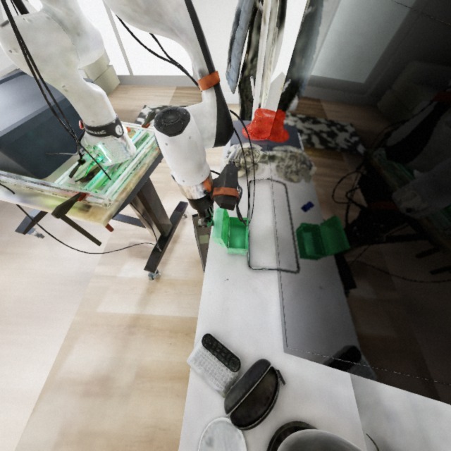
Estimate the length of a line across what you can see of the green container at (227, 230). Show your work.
Actual span ≈ 14.9 cm
Edge pixels: (228, 253), (233, 217)
Apparent span = √((233 - 228)² + (253 - 217)²) = 36 px
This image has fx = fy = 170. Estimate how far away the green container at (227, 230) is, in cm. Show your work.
Depth = focal length × actual span / apparent span = 170 × 14.9 / 36 = 70.4 cm
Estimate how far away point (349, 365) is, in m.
0.248
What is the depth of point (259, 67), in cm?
101.7
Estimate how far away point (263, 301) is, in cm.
59.1
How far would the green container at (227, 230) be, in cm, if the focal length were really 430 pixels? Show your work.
Depth = focal length × actual span / apparent span = 430 × 14.9 / 36 = 178.0 cm
